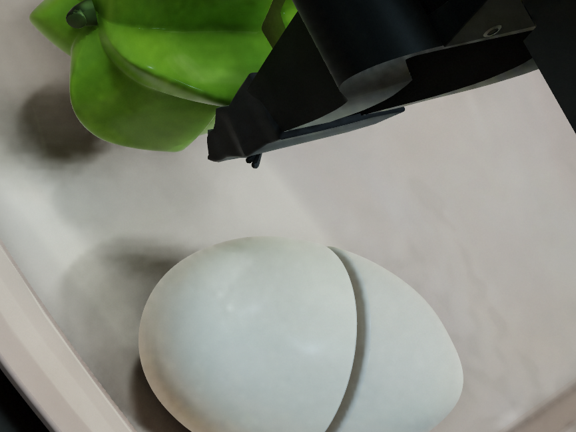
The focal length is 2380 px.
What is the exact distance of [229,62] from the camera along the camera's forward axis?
40.3 centimetres

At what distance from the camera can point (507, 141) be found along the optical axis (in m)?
0.509

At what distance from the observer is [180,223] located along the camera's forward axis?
44.6cm

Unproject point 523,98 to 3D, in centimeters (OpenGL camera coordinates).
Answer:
(5.1, 2.6, -51.9)

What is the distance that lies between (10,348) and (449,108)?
14.0 centimetres

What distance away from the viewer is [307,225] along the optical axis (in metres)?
0.464

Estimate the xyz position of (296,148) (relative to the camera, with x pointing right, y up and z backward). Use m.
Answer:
(0.002, 0.013, -0.473)

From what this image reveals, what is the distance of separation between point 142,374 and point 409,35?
0.114m

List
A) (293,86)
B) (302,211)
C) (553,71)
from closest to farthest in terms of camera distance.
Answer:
(553,71), (293,86), (302,211)

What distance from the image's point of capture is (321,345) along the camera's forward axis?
398 millimetres

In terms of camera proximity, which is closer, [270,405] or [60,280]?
[270,405]

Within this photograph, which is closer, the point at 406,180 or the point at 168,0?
the point at 168,0

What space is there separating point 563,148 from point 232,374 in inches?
5.76

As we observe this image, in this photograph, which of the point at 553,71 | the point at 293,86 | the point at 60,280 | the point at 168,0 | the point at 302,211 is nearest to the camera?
the point at 553,71

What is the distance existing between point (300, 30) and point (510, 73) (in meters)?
0.036

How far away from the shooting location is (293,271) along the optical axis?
15.81 inches

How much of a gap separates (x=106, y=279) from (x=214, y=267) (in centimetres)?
3.5

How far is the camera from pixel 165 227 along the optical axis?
44.4 centimetres

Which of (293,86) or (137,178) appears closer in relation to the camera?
(293,86)

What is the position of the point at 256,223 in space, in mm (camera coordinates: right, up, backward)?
(-6, -1, -457)

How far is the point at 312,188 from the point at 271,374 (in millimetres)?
81

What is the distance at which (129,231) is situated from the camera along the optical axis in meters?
0.438

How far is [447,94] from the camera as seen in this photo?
37.9cm
